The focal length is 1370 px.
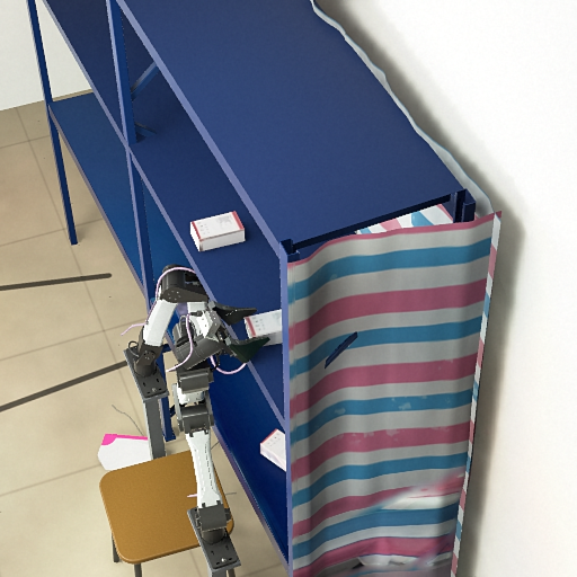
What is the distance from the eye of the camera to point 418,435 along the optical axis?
10.610 feet

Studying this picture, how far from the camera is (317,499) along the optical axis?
3.30m

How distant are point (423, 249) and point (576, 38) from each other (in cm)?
58.1

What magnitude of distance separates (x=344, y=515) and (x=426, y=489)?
0.705 feet

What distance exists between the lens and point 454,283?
287.7 cm

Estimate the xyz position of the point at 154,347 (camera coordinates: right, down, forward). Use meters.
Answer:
(-0.382, 0.169, 3.930)

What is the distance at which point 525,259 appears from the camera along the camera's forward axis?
2.85 metres

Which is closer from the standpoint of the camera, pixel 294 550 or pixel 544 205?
pixel 544 205

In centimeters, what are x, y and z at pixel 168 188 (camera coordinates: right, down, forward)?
(-32.4, -26.9, 370.6)

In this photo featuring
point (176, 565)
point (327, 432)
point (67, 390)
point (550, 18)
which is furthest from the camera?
point (67, 390)

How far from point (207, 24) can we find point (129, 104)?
54.2 centimetres

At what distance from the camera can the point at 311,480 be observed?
3.23 m

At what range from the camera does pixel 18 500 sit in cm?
462.5

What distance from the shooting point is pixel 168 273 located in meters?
3.78

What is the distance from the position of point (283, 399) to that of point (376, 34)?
909 millimetres

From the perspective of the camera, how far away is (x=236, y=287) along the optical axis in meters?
3.44

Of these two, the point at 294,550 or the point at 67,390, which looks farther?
the point at 67,390

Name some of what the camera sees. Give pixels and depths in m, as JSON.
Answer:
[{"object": "white box", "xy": [213, 227], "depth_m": 3.530}]
